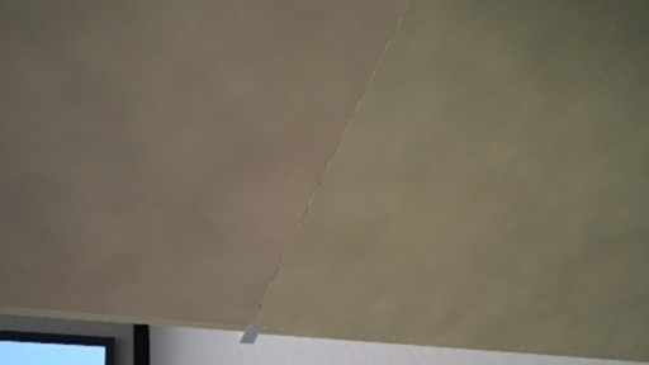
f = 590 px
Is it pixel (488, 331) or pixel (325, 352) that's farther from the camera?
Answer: Pixel (325, 352).
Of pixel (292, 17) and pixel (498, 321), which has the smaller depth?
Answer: Pixel (292, 17).
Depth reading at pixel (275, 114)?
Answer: 29.6 centimetres.
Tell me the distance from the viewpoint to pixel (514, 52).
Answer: 31.0 centimetres.
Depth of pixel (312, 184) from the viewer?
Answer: 32.9 centimetres.
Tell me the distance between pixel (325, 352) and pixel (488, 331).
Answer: 131.2 centimetres.
